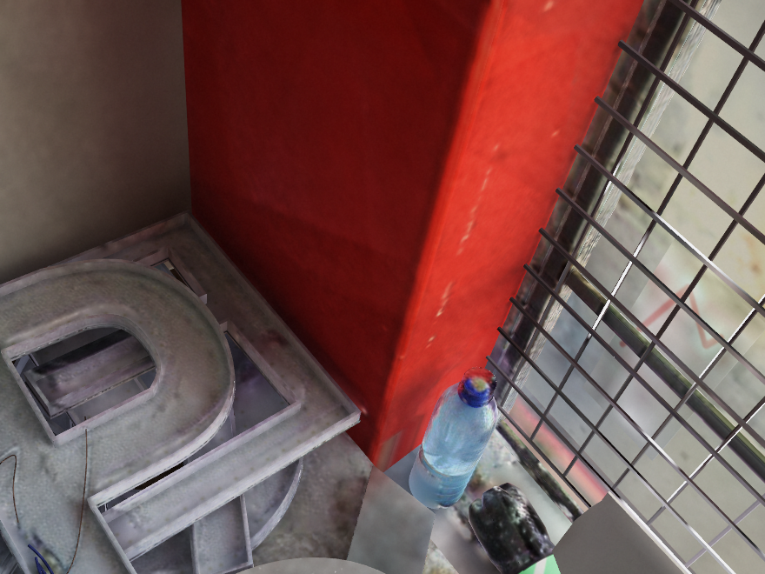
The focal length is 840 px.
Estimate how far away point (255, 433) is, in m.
0.76
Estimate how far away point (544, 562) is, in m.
0.82
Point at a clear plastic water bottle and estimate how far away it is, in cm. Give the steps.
Location: (470, 426)
Opposite edges: (424, 436), (478, 460)
Span in pixels = sqrt((478 - 424)^2 + (460 - 436)^2) = 59 px
True span ≈ 5.8 cm
Distance = focal length * true span / span in pixels = 840 * 5.8 / 59 = 82.6 cm
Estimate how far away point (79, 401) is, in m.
0.75
